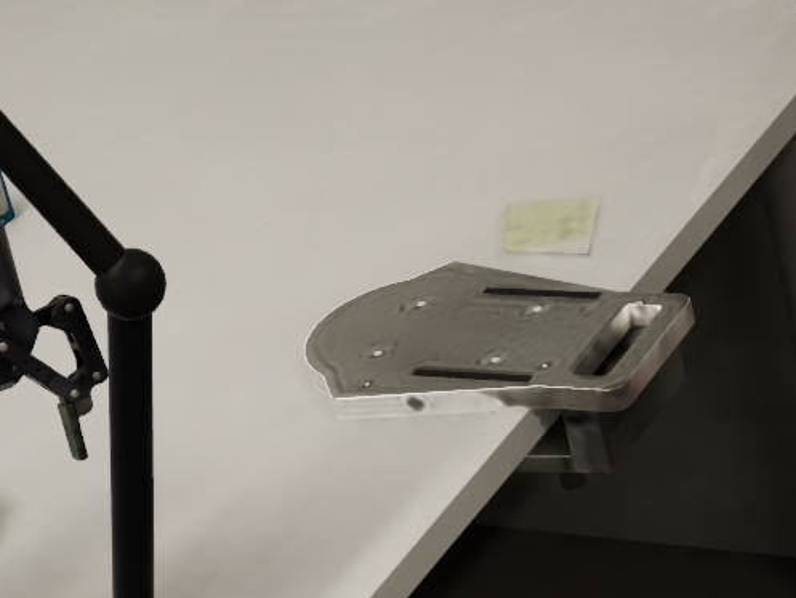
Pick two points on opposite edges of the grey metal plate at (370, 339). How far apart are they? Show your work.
Physical span ≈ 27.2 cm
Edges: (304, 345), (671, 398)
Span in pixels = √((671 − 304)² + (398 − 345)²) = 371 px
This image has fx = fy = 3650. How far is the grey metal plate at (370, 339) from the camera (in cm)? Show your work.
Distance = focal length × physical span ÷ span in pixels = 3650 × 27.2 ÷ 371 = 267.6 cm
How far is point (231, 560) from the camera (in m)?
2.512
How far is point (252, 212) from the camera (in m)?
2.962
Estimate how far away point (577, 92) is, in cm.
298.3
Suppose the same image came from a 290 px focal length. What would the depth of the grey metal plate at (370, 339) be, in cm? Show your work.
Distance = focal length × physical span ÷ span in pixels = 290 × 27.2 ÷ 371 = 21.3 cm
